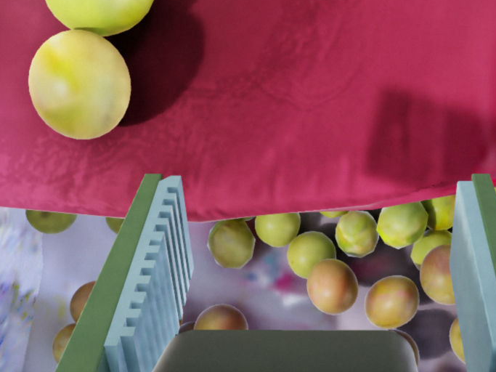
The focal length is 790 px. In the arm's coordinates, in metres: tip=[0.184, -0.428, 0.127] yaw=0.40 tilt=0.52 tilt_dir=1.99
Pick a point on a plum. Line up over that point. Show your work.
Plum: at (86, 106)
Going straight down, the gripper lands at: (326, 196)
Gap right in the picture ≈ -0.067 m
Gap up in the picture ≈ 0.025 m
Picture right, in the arm's axes = (cos(yaw), sin(yaw)) = (cos(0.40), sin(0.40)) = (0.921, 0.389)
Picture up, in the arm's axes = (-sin(yaw), cos(yaw)) = (-0.389, 0.921)
Move = gap right × picture right + gap up × picture up = -0.067 × (0.921, 0.389) + 0.025 × (-0.389, 0.921) = (-0.071, -0.003) m
Goal = tip + move = (0.184, -0.428) + (-0.071, -0.003) = (0.113, -0.431) m
Distance to move = √((-0.071)² + (-0.003)²) = 0.071 m
Already lined up (within 0.02 m)? 0.071 ≥ 0.02, so no
